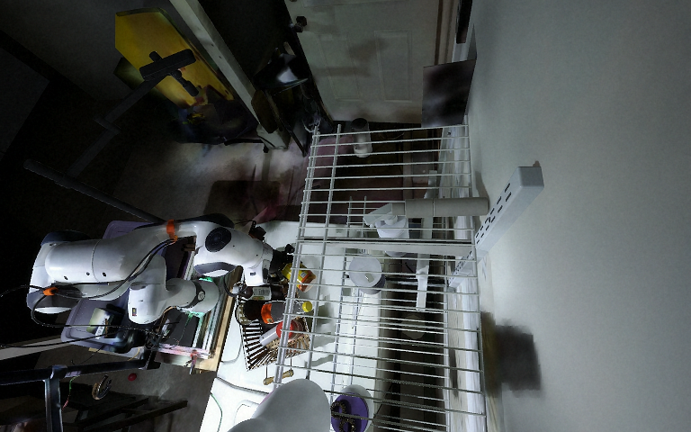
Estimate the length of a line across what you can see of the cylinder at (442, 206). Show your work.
Physical size: about 14.6 cm
Edges: (391, 209), (488, 205)
Size in pixels = sqrt((488 - 391)^2 + (209 - 205)^2) = 97 px
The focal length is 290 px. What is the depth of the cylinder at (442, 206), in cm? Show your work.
Depth = focal length * physical size / size in pixels = 290 * 14.6 / 97 = 43.6 cm
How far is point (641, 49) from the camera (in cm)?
14.8
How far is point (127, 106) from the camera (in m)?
1.125
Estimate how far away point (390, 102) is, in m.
2.093
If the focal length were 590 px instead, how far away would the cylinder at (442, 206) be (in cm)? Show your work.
Depth = focal length * physical size / size in pixels = 590 * 14.6 / 97 = 88.8 cm
